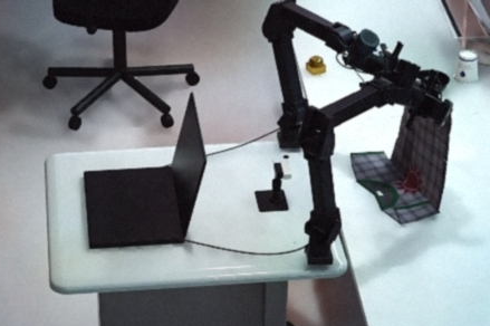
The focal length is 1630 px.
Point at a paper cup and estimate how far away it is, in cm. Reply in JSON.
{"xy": [469, 61], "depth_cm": 516.7}
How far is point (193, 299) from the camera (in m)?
4.60
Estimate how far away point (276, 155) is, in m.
4.82
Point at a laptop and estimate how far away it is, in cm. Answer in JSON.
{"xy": [156, 216], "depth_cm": 451.6}
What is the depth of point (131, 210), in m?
4.54
